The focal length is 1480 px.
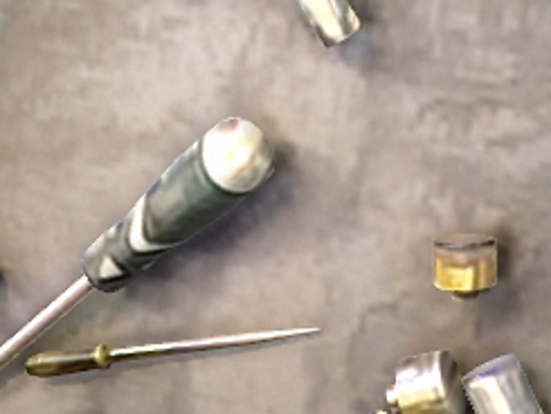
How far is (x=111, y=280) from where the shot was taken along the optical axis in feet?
2.211

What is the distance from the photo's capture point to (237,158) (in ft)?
2.076

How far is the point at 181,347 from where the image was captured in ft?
2.248

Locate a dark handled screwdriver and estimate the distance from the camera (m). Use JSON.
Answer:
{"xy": [154, 223], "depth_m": 0.656}

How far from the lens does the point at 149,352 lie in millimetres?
690

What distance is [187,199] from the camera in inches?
25.39

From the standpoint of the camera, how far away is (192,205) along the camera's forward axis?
646 millimetres

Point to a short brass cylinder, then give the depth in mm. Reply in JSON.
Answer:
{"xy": [471, 253], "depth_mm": 612}

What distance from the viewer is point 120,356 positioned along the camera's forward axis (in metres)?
0.695
